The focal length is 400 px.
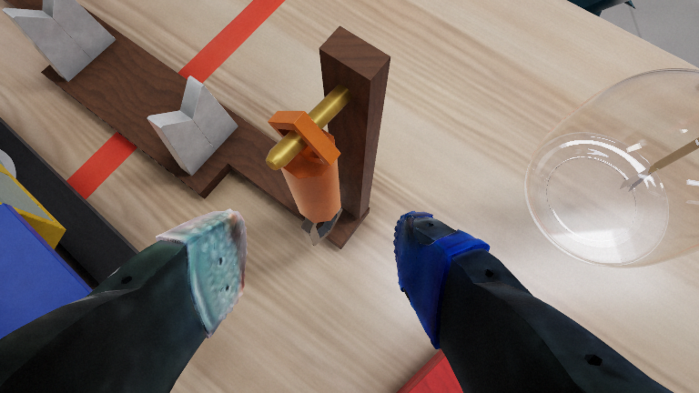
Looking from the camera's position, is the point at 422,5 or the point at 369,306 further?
the point at 422,5

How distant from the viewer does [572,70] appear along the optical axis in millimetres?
290

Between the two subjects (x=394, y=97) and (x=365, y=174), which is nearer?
(x=365, y=174)

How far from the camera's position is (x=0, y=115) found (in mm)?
279

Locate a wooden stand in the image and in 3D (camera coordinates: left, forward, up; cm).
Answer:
(175,142), at (9.5, 21.9, 3.0)

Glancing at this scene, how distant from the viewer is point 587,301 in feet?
0.781

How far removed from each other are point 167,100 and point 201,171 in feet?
0.193

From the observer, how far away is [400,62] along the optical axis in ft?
0.958

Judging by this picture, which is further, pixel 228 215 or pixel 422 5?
pixel 422 5

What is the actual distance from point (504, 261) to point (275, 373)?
0.493ft

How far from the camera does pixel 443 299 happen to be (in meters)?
0.091

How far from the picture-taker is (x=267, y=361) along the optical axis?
22.8 centimetres

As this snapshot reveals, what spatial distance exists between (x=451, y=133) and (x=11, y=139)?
290 millimetres

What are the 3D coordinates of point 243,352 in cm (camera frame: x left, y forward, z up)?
(6.1, 22.9, -8.9)

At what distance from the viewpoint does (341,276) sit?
0.243 m

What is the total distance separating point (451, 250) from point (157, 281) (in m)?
0.060

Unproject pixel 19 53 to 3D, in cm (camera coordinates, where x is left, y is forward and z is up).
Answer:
(24.2, 29.5, 10.5)

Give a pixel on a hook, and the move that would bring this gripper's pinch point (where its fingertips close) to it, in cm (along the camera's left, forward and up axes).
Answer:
[314, 167], offset (0.3, 0.3, 1.3)

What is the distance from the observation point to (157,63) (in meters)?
0.280
